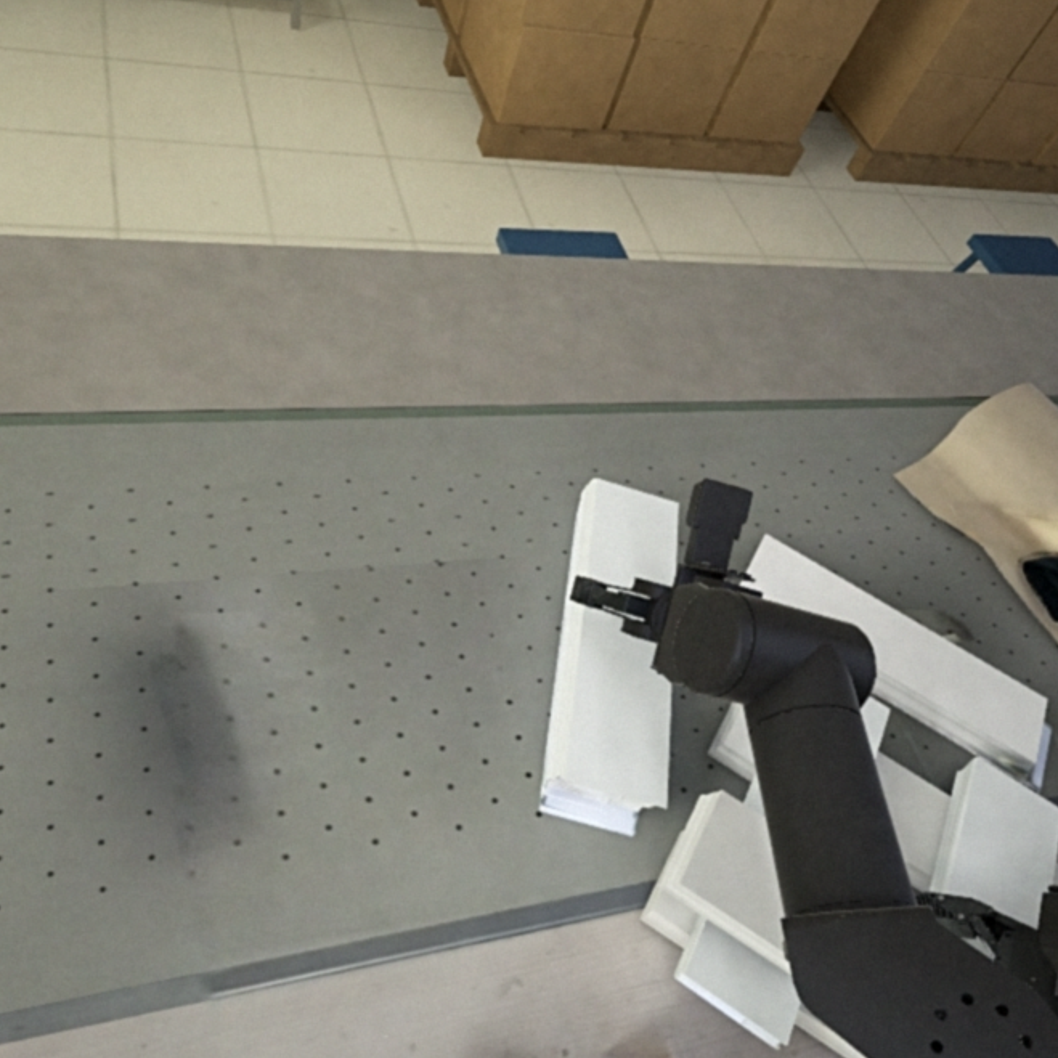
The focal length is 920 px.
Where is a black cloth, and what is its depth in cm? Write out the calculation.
Position in the image: (1050, 580)
Edges: (1053, 555), (1053, 621)
Apparent size = 621 − 555 = 66 px
Real size ≈ 9.0 cm
Depth = focal length × real size / apparent size = 920 × 9.0 / 66 = 125.5 cm
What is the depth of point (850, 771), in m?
0.566
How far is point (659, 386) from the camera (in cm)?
130.6
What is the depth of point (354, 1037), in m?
0.758
